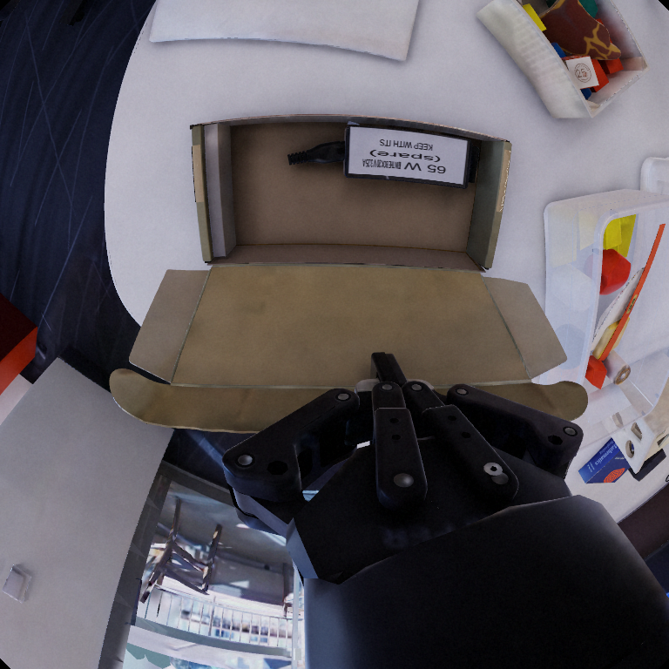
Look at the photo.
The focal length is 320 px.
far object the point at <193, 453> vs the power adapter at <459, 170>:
point at <193, 453>
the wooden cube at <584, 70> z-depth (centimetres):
15
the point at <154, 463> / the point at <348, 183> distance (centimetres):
141
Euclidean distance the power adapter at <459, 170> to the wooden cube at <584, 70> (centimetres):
16
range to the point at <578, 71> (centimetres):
15
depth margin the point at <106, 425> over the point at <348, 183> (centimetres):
87
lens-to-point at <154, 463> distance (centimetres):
118
